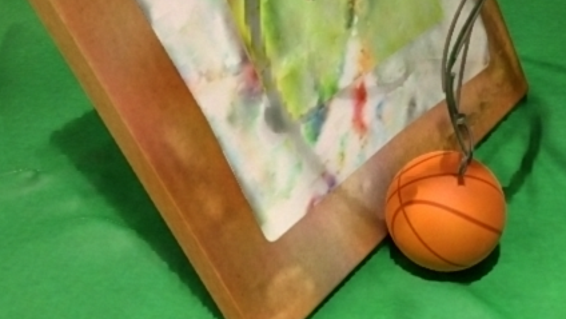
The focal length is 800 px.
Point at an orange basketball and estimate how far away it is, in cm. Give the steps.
Location: (446, 231)
Edge pixels: (386, 210), (505, 210)
Apparent size = 505 - 386 = 119 px
Real size: about 5.7 cm
Depth = focal length * real size / apparent size = 800 * 5.7 / 119 = 38.3 cm
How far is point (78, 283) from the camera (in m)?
0.421
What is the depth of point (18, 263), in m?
0.434
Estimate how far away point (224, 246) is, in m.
0.354
